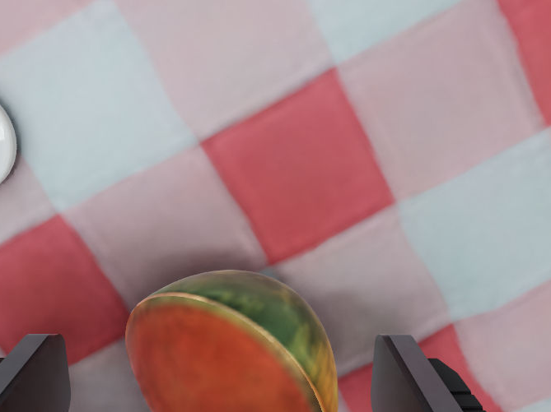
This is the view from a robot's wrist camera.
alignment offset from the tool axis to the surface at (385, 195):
0.043 m right; 0.036 m up
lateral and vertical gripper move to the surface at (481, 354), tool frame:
0.075 m right; 0.013 m down
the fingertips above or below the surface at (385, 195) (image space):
below
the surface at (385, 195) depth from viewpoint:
0.113 m
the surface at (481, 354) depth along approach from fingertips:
0.022 m
